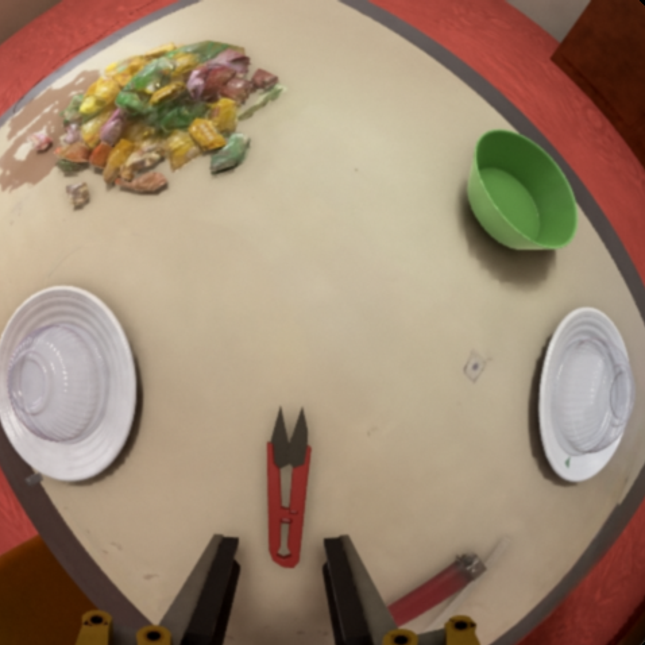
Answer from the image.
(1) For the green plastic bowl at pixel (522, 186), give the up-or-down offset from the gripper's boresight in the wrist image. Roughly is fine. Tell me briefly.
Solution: 9 inches up.
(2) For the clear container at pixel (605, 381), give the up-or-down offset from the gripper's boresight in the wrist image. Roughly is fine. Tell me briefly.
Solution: 3 inches up.
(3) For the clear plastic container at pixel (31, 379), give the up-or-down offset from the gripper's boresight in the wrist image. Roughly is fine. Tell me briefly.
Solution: 3 inches up.
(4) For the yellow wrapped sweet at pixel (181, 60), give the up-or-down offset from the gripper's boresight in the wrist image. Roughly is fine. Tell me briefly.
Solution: 14 inches up.
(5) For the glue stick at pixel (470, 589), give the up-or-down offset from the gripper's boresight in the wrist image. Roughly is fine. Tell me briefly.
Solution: 3 inches down.
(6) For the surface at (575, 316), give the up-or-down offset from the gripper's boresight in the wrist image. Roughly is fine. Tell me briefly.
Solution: 5 inches up.
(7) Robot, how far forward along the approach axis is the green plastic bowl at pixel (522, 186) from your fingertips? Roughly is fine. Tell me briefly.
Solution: 2 inches along the approach axis.
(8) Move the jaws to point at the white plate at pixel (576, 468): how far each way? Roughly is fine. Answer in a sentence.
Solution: Correction is 9 inches right and 0 inches up.
